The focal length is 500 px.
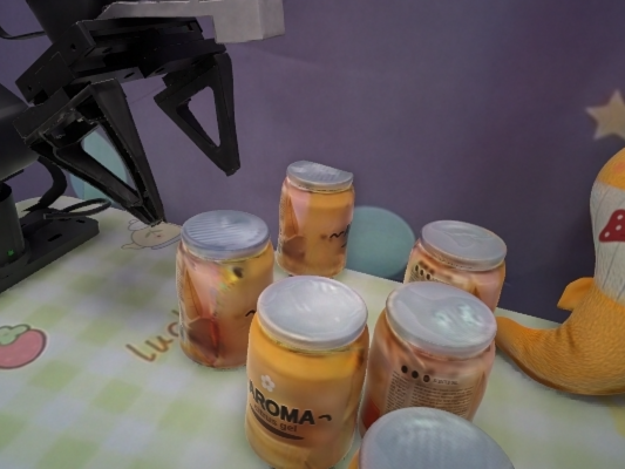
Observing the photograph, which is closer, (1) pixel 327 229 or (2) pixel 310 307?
(2) pixel 310 307

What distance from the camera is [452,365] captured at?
0.239 metres

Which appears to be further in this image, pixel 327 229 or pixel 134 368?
pixel 327 229

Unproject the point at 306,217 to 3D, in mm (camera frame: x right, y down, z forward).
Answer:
(-5, -14, 408)

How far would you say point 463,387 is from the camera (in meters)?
0.244

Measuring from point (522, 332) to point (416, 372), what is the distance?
0.155 meters

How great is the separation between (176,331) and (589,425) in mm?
283

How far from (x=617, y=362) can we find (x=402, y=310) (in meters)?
0.162

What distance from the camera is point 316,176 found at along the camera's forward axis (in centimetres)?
41.0

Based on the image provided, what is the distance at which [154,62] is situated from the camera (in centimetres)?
28.3

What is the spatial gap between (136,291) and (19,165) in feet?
0.415

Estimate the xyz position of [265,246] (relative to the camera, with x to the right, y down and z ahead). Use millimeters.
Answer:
(-29, 8, 312)

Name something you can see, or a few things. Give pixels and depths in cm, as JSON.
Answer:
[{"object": "orange jar", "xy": [328, 215], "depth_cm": 40.8}]

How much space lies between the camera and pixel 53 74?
9.96 inches

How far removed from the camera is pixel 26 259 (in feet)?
1.313

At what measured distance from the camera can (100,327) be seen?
0.359 m

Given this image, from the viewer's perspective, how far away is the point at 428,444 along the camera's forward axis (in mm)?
184
